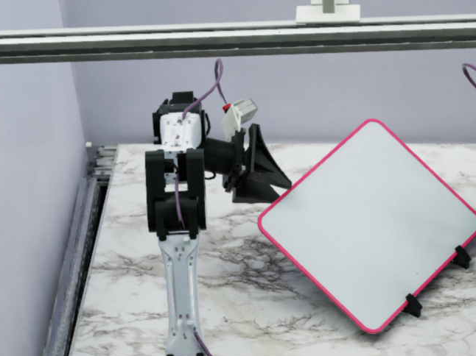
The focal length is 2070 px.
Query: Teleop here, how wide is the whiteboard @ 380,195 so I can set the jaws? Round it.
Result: 0.3 metres
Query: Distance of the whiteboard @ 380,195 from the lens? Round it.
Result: 3.6 metres
